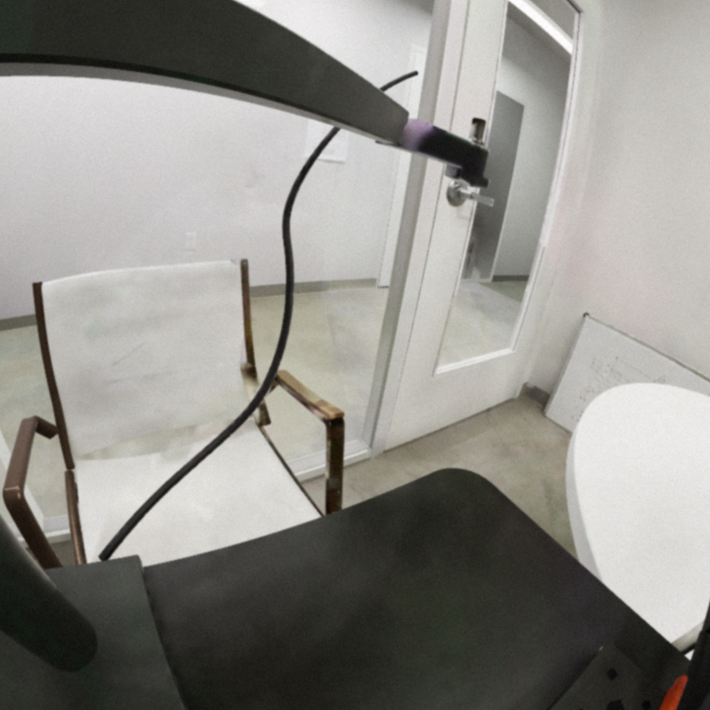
the white chair at x=138, y=360 camera distance: 0.650 meters
farther from lens, pixel x=558, y=310 or pixel x=645, y=294: pixel x=558, y=310
pixel x=555, y=359 distance from viewpoint: 1.783 meters
lens-to-pixel x=643, y=435 distance: 0.478 meters
